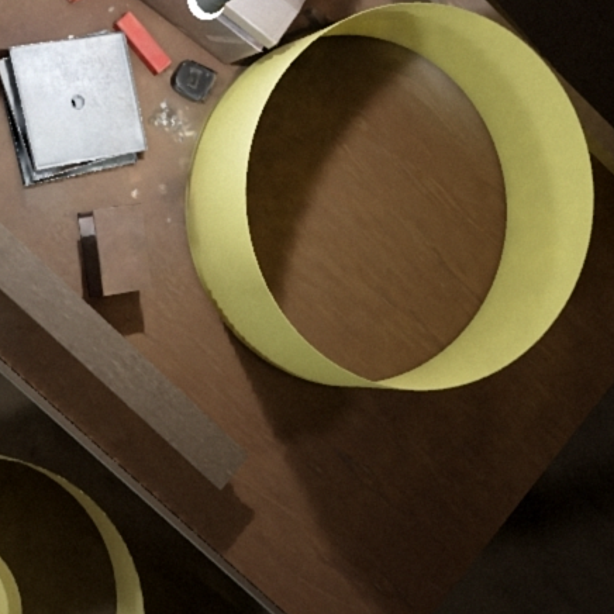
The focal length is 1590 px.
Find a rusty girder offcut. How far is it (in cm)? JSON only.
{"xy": [123, 269], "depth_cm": 305.9}
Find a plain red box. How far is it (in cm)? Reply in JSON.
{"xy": [142, 45], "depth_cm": 309.8}
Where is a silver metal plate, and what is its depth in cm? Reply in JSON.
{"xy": [48, 110], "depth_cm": 305.3}
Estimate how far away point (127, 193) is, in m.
3.152
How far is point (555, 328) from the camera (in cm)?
351.1
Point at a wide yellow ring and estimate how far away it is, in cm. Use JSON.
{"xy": [544, 265], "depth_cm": 327.4}
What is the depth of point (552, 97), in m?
3.137
